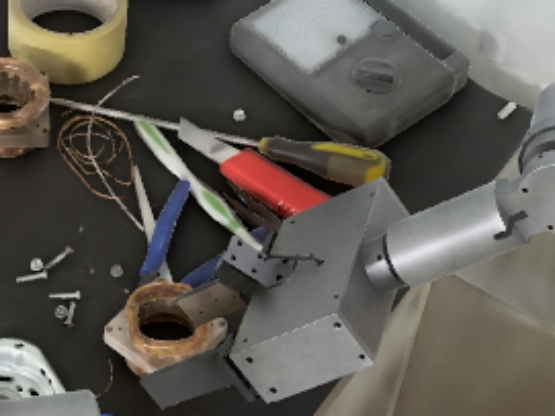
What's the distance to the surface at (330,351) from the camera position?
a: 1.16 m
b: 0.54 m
a
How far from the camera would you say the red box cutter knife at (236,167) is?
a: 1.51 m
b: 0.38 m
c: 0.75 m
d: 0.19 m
a
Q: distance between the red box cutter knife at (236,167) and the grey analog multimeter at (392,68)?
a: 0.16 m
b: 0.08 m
a
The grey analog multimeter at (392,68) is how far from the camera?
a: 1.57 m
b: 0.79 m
a
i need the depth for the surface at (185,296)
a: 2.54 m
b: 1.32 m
b
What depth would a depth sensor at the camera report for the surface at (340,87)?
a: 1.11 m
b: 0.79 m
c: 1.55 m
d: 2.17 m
c
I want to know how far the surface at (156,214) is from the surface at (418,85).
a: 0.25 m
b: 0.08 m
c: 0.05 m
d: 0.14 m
a
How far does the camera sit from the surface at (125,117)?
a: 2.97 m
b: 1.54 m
b
